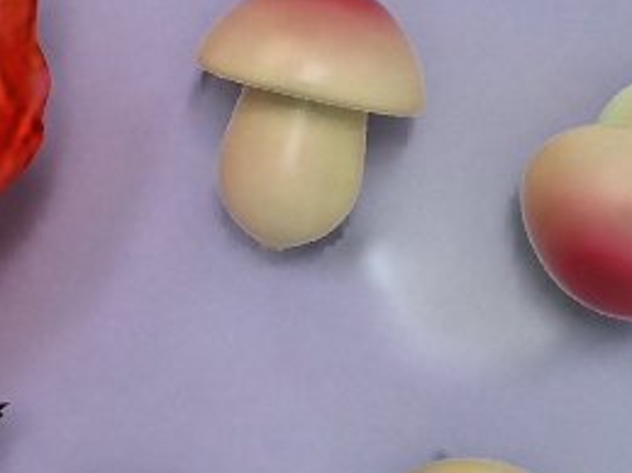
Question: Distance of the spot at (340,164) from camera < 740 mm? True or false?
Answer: True

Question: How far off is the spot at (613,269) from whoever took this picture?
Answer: Around 454 mm

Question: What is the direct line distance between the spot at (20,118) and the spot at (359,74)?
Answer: Around 92 mm

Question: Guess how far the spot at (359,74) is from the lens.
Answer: Around 449 mm

